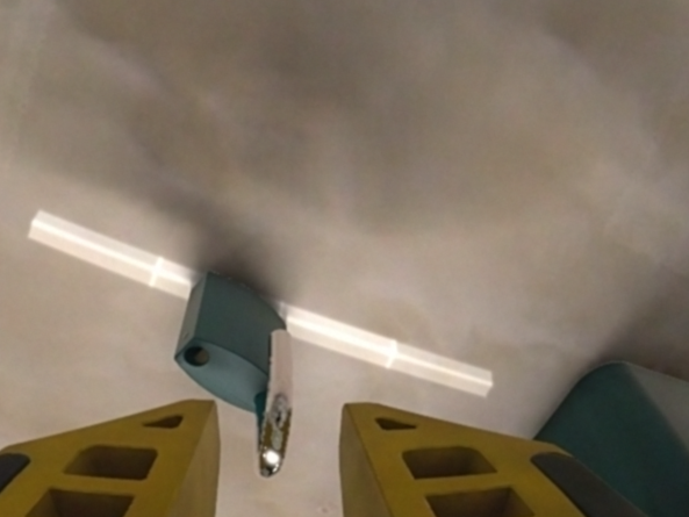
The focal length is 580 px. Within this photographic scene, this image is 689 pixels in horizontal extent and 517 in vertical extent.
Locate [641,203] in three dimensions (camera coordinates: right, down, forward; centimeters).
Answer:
(7.3, -1.2, 13.0)

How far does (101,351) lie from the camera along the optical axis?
0.132 meters

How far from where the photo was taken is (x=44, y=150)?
0.354ft

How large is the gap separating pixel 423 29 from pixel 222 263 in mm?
64

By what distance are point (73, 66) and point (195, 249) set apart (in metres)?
0.046

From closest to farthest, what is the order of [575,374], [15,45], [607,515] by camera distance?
1. [607,515]
2. [15,45]
3. [575,374]

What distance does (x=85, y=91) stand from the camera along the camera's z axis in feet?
0.340

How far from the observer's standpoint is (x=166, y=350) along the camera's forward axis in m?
0.134

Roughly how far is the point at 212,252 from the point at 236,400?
33 mm

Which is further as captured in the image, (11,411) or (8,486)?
(11,411)

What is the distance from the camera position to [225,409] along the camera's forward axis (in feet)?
0.471

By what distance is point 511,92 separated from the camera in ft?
0.373

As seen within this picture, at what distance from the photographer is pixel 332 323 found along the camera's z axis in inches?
5.29

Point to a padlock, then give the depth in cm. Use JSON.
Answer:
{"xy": [220, 359], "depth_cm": 10.4}

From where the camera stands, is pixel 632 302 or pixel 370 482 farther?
pixel 632 302

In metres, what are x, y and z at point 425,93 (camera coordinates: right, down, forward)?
(0.017, -0.032, 0.112)

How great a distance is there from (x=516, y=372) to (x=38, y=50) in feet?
0.449

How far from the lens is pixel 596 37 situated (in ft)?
0.361
